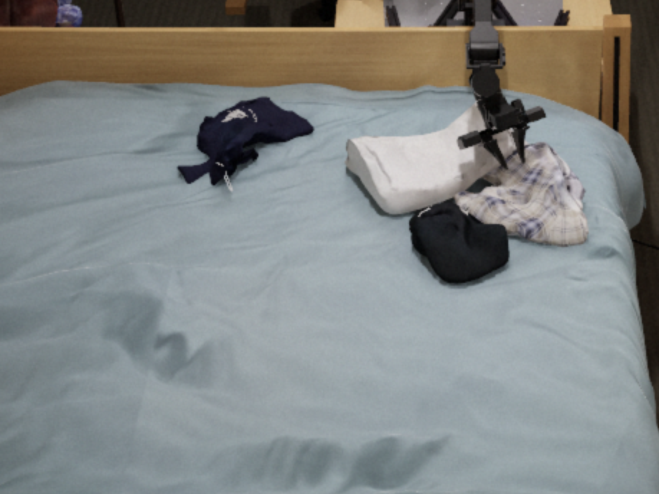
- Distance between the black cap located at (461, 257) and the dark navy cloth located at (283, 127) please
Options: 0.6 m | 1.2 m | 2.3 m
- 0.6 m
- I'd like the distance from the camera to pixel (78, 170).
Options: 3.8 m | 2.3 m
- 3.8 m
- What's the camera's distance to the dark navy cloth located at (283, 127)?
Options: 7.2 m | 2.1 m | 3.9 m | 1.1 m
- 3.9 m
